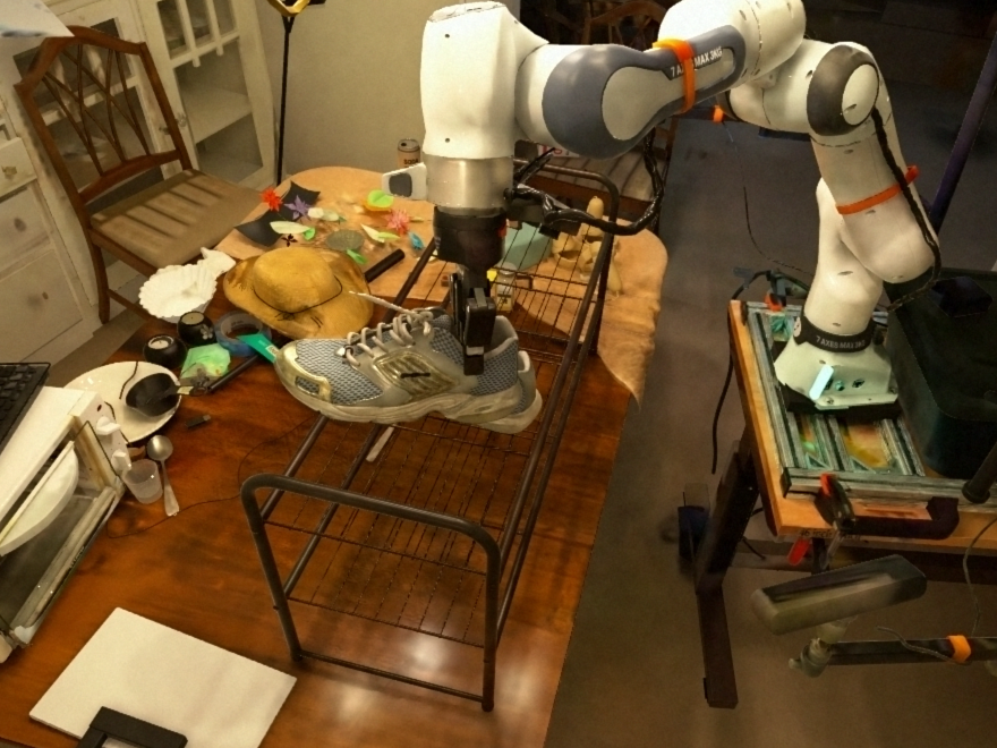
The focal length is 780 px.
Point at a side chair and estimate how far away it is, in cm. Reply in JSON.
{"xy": [156, 239], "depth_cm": 234.9}
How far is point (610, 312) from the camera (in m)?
1.76
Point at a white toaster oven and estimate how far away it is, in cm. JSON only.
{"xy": [57, 464], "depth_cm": 109.7}
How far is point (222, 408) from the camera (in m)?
1.47
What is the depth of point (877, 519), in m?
1.25
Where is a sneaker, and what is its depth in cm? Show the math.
Position in the image: (390, 370)
Endpoints: (284, 346), (520, 385)
Apparent size = sqrt((520 - 284)^2 + (385 - 346)^2) = 239 px
True size ≈ 25.8 cm
Depth = focal length * true size / apparent size = 780 * 25.8 / 239 = 84.2 cm
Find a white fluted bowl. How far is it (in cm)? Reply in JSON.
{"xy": [179, 292], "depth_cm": 168.9}
